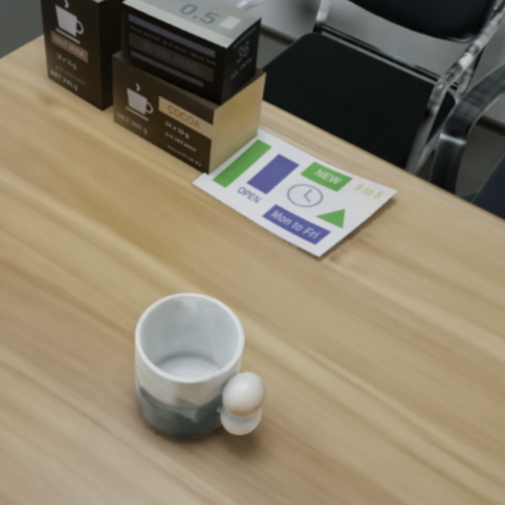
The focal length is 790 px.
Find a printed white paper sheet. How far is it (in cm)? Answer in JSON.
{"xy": [276, 177], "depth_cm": 93.8}
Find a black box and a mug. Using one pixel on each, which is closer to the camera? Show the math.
Black box: pixel (204, 32), depth ≈ 82.8 cm
Mug: pixel (208, 384), depth ≈ 62.9 cm
Comparison: 62.9 < 82.8
Closer: mug
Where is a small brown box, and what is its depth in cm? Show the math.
Pixel: (133, 90)
Opposite edges: (113, 106), (258, 125)
Size in the image = √((258 - 113)² + (125 - 106)²) = 146 px
Actual size ≈ 17.6 cm
Depth = focal length × actual size / size in the image = 790 × 17.6 / 146 = 95.2 cm
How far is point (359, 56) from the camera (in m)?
1.906
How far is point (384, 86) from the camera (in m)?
1.832
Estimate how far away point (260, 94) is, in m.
0.937
